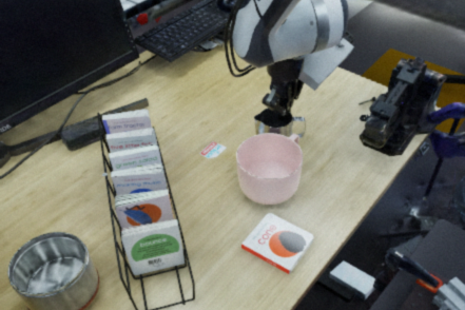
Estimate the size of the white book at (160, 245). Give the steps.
True size ≈ 8.9 cm
Edge pixels: (125, 252), (181, 241)
Size in pixels = √((181 − 125)² + (252 − 241)²) = 57 px
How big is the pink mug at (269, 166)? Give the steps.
True size ≈ 14.4 cm
Edge pixels: (269, 133), (269, 204)
Size in pixels = 204 − 133 = 71 px
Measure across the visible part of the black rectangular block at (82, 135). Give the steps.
True size ≈ 5.5 cm
Edge pixels: (77, 123), (87, 146)
Size in pixels = √((87 − 77)² + (146 − 123)²) = 25 px
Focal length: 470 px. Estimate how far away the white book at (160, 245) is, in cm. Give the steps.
Distance from the camera = focal length × true size ÷ size in pixels = 470 × 8.9 ÷ 57 = 73.4 cm
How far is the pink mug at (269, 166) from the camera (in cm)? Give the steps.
Distance from the camera = focal length × true size ÷ size in pixels = 470 × 14.4 ÷ 71 = 95.3 cm
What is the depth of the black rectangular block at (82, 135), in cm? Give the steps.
Distance from the camera = focal length × true size ÷ size in pixels = 470 × 5.5 ÷ 25 = 103.4 cm
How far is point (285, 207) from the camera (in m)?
0.905
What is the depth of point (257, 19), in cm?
62.3
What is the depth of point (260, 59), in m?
0.676
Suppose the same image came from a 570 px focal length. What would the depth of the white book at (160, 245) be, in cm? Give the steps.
Distance from the camera = focal length × true size ÷ size in pixels = 570 × 8.9 ÷ 57 = 89.0 cm
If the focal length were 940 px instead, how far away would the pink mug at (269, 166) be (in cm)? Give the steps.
Distance from the camera = focal length × true size ÷ size in pixels = 940 × 14.4 ÷ 71 = 190.6 cm
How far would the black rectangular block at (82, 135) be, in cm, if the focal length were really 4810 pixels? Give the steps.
Distance from the camera = focal length × true size ÷ size in pixels = 4810 × 5.5 ÷ 25 = 1058.2 cm
